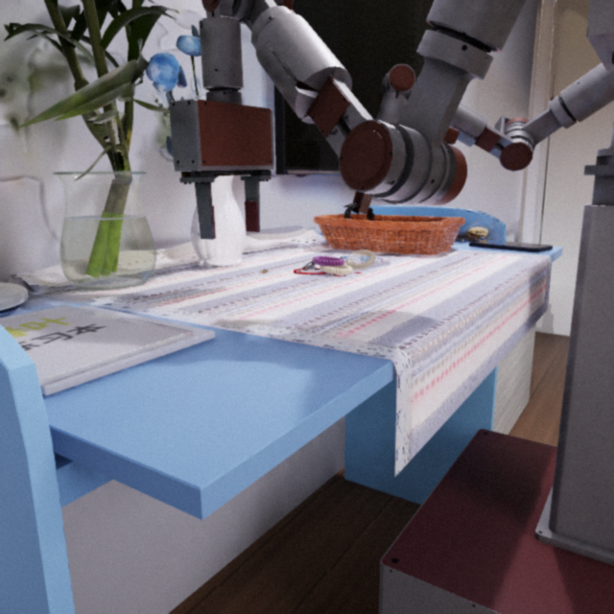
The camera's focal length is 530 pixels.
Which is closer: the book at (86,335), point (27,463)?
point (27,463)
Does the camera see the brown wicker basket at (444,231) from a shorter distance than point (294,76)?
no
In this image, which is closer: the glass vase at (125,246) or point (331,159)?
the glass vase at (125,246)
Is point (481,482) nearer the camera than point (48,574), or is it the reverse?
point (48,574)
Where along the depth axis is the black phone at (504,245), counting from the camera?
around 113.7 centimeters
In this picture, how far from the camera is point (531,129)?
around 125.3 centimeters
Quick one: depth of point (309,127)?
around 119.6 centimeters
